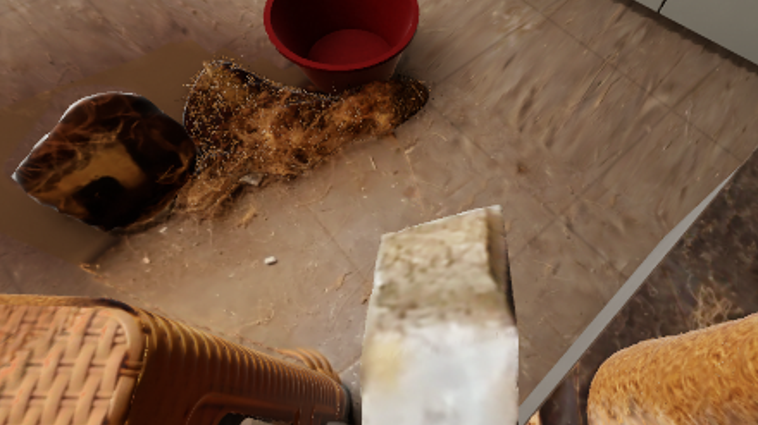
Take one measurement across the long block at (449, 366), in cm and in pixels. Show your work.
Physical span ≈ 3.4 cm
Edge pixels: (360, 368), (518, 366)
Span in pixels = √((518 - 360)² + (368 - 366)²) = 158 px
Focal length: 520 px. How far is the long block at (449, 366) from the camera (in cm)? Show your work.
Depth = focal length · physical span / span in pixels = 520 · 3.4 / 158 = 11.2 cm
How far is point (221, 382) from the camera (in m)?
0.405
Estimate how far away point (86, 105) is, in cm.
94.6
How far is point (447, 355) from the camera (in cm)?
11.1
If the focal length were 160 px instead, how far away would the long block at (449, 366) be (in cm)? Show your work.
Depth = focal length · physical span / span in pixels = 160 · 3.4 / 158 = 3.4 cm
